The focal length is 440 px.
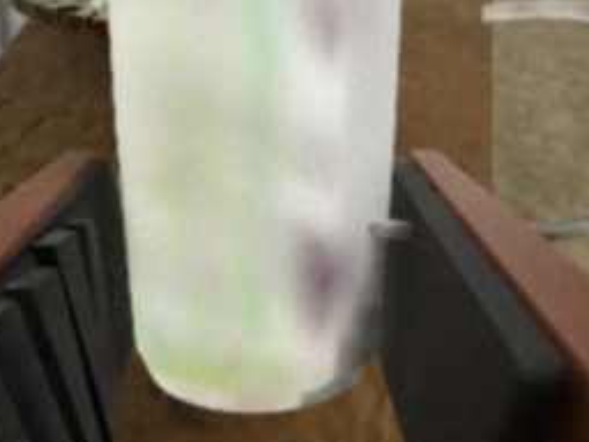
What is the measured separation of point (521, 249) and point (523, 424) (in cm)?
1.4

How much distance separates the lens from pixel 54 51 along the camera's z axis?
300 millimetres

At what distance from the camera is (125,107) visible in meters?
0.04

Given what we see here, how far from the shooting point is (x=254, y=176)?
4.1 cm

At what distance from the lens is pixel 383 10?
4.5cm

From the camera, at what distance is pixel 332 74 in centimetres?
4.1

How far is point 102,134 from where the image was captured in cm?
27.0

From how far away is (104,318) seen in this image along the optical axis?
0.160ft

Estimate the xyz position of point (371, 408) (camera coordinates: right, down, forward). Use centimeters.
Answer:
(3.5, 8.6, 20.7)

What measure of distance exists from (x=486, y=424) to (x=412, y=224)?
20 millimetres

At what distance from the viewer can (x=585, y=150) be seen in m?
0.88

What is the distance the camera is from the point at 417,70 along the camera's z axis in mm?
307

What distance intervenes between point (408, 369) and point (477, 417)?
0.62 inches

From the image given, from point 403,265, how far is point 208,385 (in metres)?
0.02

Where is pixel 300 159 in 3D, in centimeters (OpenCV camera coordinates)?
(0.0, -0.6, 4.1)

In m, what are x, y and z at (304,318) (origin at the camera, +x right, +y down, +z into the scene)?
(0.001, 0.010, 0.045)
